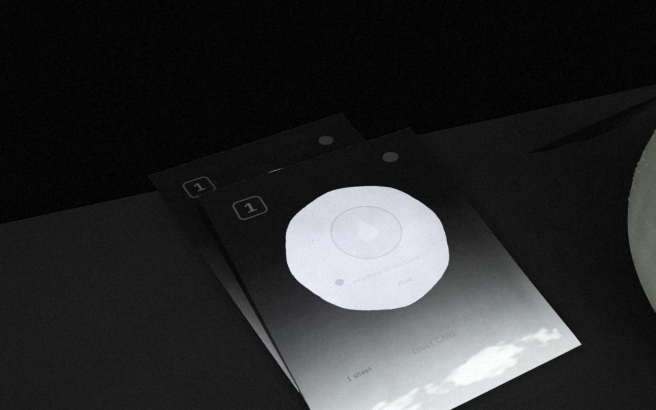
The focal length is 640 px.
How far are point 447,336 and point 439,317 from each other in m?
0.01

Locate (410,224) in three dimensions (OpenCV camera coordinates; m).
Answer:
(0.045, 0.011, 0.343)

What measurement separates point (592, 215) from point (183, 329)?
252 mm

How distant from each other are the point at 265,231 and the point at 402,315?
8.6cm

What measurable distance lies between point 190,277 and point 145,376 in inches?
2.52

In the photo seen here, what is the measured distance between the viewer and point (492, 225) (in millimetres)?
383

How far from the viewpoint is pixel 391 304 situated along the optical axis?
12.15 inches

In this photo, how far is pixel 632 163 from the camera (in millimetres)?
429

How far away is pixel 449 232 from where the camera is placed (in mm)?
342

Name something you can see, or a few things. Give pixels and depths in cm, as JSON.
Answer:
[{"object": "packet", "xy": [364, 225], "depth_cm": 34.1}]

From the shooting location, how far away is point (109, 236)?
37.3cm

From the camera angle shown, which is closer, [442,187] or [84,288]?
[84,288]

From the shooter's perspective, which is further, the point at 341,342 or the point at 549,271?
the point at 549,271

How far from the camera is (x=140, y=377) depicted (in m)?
0.30

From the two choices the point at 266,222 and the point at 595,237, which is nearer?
the point at 266,222

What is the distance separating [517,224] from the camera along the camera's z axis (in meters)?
0.38

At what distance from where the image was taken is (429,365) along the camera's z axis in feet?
0.95

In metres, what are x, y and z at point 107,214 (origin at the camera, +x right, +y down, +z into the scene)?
(-0.134, 0.006, 0.387)
